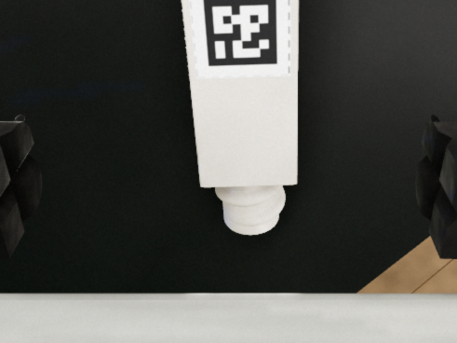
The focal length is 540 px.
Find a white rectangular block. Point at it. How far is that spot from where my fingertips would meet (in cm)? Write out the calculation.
Where the fingertips would meet: at (228, 153), depth ≈ 9.9 cm
White rectangular block: at (237, 132), depth ≈ 16.5 cm
Forward = object depth - fingertip depth = 16.5 - 9.9 = 6.6 cm
Right of the fingertips ≈ 0.0 cm
Down from the fingertips ≈ -0.2 cm
Total distance = √(forward² + right² + down²) = √(6.6² + 0.0² + (-0.2)²) = 6.6 cm
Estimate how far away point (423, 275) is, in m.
1.240
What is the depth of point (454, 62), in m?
0.189
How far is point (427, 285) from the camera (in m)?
1.256
